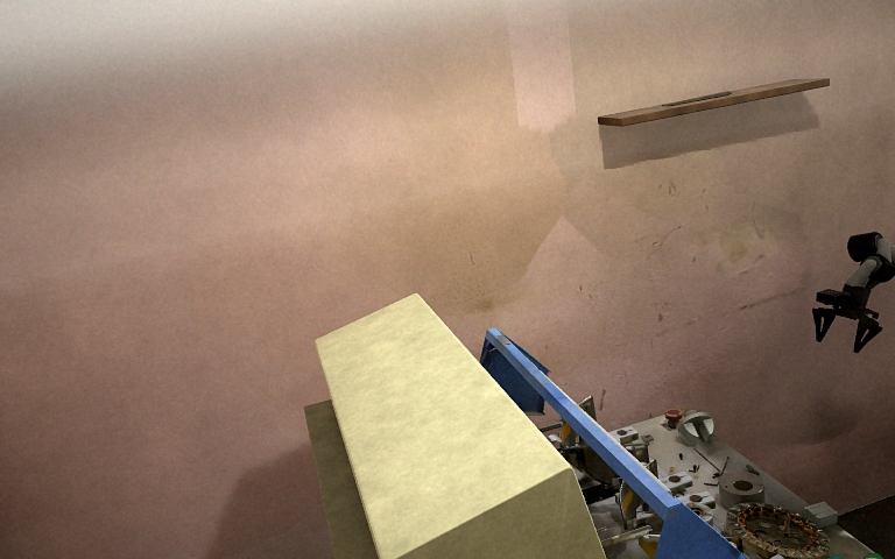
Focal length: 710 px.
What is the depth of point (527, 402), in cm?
159.8
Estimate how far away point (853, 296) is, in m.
1.607
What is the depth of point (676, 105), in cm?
176.3
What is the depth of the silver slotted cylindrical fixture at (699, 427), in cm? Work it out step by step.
Actual span ≈ 7.8 cm
Opposite edges: (677, 427), (714, 427)
Span in pixels = 714 - 677 = 37 px
Depth = focal length · actual span / span in pixels = 710 · 7.8 / 37 = 149.7 cm
